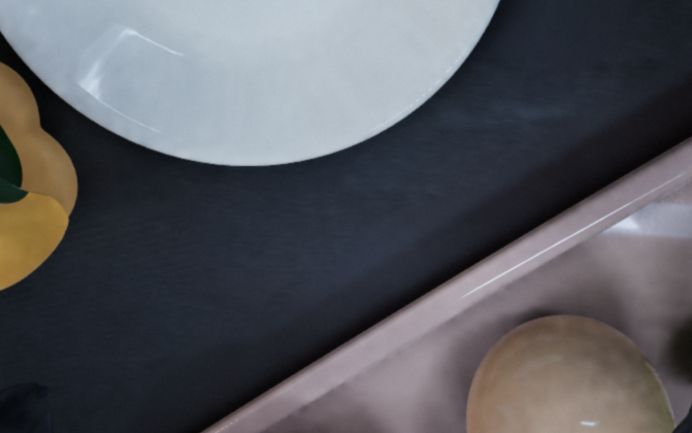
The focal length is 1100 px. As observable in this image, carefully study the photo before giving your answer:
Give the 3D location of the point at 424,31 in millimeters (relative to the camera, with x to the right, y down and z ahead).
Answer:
(15, -34, 206)

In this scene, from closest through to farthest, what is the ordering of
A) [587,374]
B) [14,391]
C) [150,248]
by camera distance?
[14,391], [587,374], [150,248]

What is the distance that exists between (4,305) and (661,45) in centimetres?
14.8

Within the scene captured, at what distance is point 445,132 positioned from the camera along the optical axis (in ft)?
0.73

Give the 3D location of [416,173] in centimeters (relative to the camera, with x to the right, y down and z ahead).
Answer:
(1.4, -0.9, 22.8)

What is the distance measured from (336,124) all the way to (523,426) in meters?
0.07

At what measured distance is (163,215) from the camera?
0.761 feet

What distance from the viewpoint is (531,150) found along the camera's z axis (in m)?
0.23

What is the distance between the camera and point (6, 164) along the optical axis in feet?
0.67

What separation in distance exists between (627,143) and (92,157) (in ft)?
0.36

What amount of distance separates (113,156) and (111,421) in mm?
66

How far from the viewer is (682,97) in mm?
220

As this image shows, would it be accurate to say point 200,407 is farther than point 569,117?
Yes

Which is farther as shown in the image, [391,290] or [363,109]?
[391,290]

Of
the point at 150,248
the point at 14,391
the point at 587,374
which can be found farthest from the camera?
the point at 150,248

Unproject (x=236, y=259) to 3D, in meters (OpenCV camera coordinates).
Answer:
(-0.023, 0.009, 0.236)

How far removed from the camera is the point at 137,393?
0.25 meters

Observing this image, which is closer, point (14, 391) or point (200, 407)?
point (14, 391)

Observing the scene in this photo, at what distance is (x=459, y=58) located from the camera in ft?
0.67

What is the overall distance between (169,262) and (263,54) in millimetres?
52

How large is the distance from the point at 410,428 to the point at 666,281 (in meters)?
0.07

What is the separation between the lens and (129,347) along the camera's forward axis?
0.807 ft

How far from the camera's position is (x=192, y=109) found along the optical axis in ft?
0.70
